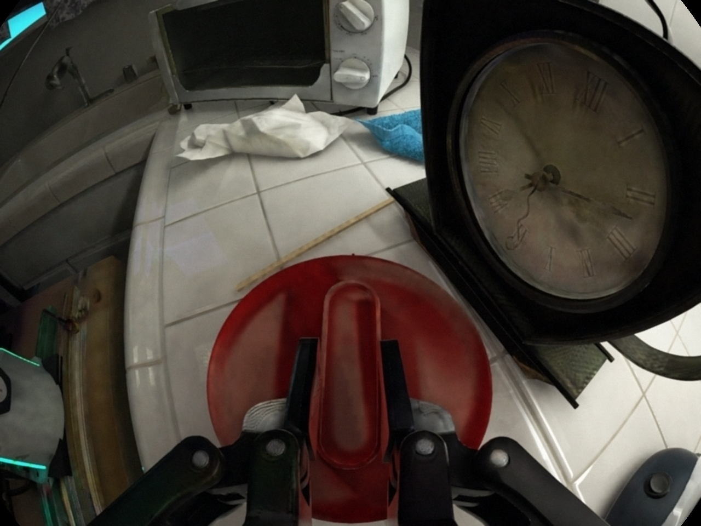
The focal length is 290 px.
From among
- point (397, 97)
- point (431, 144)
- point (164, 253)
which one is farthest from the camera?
point (397, 97)

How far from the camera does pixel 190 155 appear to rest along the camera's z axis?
0.26 metres

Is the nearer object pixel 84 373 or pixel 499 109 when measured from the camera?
pixel 499 109

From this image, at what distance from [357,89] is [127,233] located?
23.11 inches

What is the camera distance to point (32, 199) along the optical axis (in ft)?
1.05

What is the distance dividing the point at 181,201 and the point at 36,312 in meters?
0.48

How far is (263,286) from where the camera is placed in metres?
0.13

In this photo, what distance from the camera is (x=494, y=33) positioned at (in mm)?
94

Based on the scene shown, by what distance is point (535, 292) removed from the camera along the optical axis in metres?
0.14

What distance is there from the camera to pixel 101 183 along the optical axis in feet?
1.37

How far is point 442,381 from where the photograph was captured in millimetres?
109

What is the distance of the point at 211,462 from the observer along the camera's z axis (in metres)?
0.05

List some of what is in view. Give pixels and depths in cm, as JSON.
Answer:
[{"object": "thin wooden skewer", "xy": [374, 210], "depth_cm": 24.3}, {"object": "white crumpled paper towel", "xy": [282, 136], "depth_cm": 27.5}]

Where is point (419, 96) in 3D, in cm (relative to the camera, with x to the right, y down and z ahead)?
(11.0, -26.6, 40.6)

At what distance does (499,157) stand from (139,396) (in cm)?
27.3

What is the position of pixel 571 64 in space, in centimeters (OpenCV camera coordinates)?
(9.2, -8.2, 7.6)

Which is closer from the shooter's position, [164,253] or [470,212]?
[470,212]

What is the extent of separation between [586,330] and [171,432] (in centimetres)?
24.9
